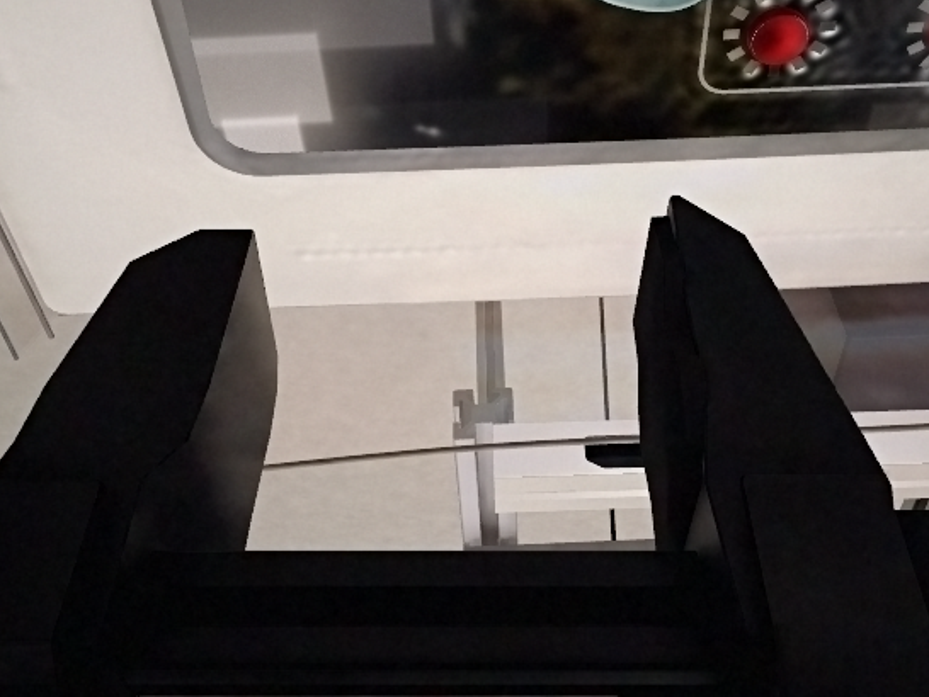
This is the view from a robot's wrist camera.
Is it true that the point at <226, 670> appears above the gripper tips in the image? no
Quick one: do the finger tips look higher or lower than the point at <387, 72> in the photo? lower
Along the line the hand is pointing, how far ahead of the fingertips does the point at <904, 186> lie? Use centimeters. 9.2
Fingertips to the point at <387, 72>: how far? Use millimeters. 95
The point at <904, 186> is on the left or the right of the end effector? right
